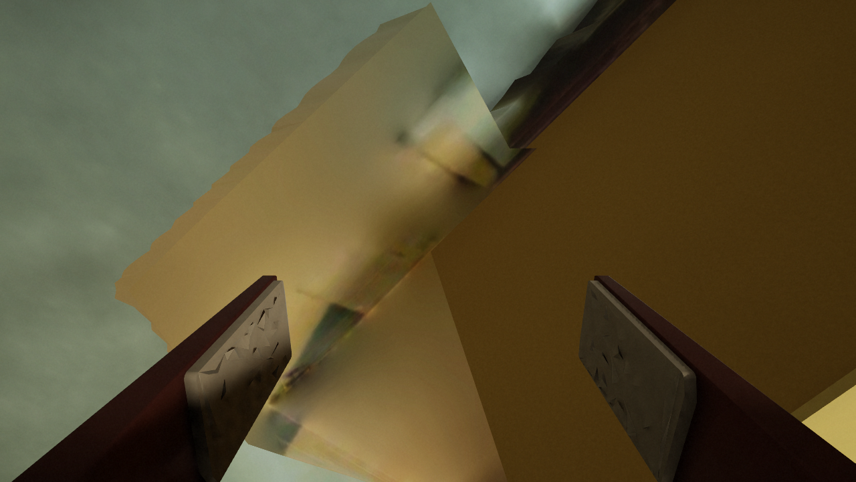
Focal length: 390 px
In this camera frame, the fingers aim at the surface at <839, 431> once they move down.
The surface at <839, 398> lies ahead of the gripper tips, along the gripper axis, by 0.113 m.
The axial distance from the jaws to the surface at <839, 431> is 0.118 m.
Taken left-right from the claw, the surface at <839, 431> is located 0.267 m right.
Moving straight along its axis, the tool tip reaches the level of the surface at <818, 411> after 0.113 m.
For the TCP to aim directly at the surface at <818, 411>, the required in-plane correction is 0.243 m right and 0.125 m down.
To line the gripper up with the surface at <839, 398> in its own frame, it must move 0.116 m down.
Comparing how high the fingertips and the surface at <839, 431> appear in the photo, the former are higher.
